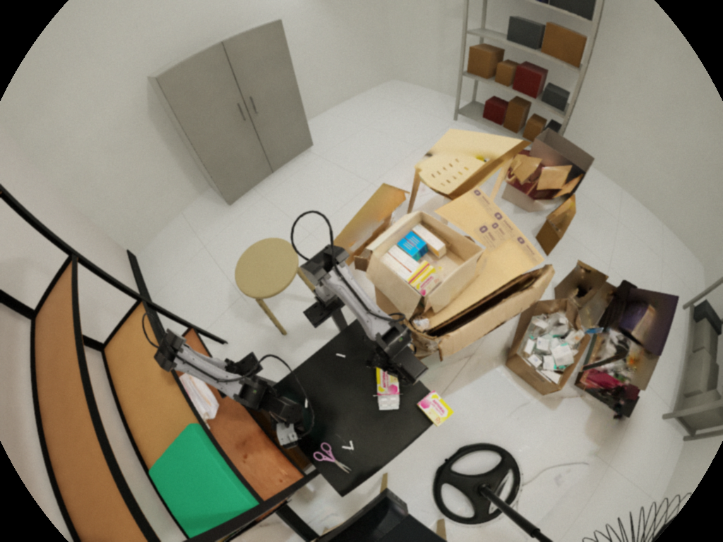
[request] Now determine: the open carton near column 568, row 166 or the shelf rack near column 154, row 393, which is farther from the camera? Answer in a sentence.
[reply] The open carton is the farther one.
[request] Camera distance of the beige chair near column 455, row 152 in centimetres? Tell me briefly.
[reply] 139.0 cm or so.
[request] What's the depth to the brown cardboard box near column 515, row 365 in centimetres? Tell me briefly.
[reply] Somewhere near 113.9 cm.
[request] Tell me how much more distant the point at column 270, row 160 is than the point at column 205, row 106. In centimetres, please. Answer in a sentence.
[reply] I'd say 67.8 cm.
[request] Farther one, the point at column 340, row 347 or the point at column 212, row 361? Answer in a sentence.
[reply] I'd go with the point at column 340, row 347.
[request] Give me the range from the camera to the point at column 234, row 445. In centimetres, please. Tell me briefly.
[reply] Roughly 87.6 cm from the viewpoint.
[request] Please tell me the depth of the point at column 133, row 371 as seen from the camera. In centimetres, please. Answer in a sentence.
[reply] That's 71.4 cm.
